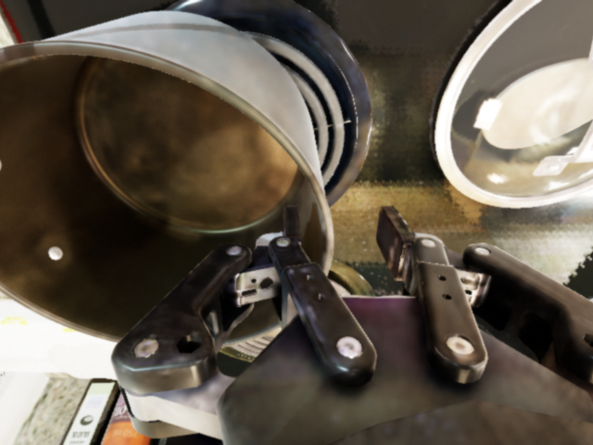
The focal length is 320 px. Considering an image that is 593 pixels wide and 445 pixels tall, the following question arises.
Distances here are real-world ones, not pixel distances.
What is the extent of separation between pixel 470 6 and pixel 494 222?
7.60 inches

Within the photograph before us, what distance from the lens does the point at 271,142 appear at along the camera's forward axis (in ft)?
0.753

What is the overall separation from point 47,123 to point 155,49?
13.1 cm

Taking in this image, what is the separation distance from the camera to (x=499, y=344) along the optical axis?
0.271 ft

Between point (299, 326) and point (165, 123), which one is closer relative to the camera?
point (299, 326)

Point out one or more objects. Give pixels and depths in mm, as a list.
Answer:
- stove burner coil (321, 144): 237 mm

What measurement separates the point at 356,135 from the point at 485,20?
104mm

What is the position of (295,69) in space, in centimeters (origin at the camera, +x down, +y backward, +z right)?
(-11.9, -24.6, -0.1)

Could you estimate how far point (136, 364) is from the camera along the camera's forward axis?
2.81 inches

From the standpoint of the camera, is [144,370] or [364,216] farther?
[364,216]

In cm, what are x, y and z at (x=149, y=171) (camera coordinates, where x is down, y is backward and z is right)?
(-3.9, -24.3, -11.3)

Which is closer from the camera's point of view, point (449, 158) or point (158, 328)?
point (158, 328)

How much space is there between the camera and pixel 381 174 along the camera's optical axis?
0.884ft

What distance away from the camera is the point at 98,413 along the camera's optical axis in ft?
1.595

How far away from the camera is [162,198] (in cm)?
25.9

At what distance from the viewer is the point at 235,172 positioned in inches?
9.62

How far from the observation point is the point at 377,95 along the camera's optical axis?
0.228 meters

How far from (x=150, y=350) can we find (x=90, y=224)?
18.7 centimetres
